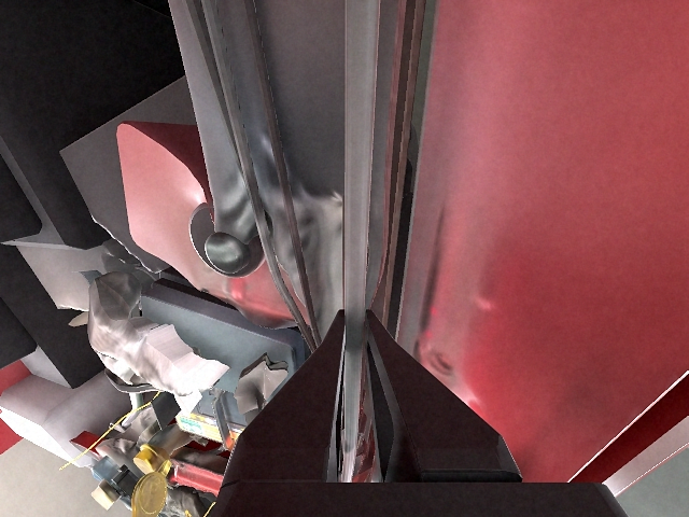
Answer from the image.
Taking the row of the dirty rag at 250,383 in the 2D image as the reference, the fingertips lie above it.
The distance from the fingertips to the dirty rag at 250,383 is 16.8 cm.
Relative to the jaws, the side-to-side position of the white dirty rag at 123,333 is 21.5 cm left.
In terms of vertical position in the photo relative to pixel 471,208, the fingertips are further down.
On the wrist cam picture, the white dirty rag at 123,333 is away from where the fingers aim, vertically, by 8.9 cm down.
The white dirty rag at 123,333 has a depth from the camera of 23.1 cm.
